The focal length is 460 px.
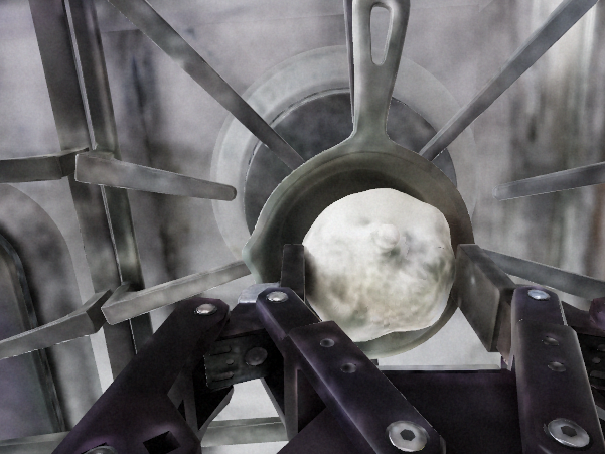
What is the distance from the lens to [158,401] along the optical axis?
84mm

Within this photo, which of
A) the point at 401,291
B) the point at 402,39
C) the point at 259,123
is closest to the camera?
the point at 401,291

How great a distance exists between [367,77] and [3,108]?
0.728ft

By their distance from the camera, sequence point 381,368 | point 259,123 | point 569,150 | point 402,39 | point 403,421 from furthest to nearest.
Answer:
point 569,150, point 259,123, point 402,39, point 381,368, point 403,421

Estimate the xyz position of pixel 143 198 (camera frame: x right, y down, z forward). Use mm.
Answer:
(-99, -17, 285)

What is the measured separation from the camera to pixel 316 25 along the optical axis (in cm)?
25.7

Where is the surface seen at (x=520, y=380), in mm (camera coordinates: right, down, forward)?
(42, 29, 87)

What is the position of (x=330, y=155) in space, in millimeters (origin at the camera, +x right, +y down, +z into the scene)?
(11, -28, 179)

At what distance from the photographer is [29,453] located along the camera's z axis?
0.25 m

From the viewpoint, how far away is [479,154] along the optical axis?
277 millimetres

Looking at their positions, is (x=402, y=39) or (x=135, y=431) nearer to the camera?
(x=135, y=431)

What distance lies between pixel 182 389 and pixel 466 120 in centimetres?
16.4

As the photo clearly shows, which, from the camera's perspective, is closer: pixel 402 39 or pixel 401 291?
pixel 401 291

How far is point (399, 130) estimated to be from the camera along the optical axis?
9.27 inches

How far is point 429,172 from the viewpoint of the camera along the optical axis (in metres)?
0.18

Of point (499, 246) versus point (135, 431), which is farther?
point (499, 246)

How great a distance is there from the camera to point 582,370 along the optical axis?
0.09m

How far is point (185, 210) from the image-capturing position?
0.29 metres

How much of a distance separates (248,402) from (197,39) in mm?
241

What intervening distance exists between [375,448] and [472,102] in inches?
6.60

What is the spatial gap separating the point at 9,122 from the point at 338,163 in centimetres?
20.9

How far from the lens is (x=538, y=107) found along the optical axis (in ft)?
0.85

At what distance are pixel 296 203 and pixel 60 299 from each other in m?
0.19
